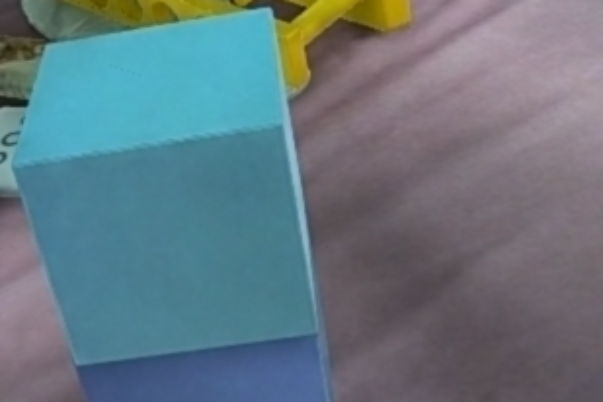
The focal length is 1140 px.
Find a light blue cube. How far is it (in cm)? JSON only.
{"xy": [112, 137], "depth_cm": 29.1}
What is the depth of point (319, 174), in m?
0.511
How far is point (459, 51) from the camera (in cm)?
58.2
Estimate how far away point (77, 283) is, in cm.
31.0
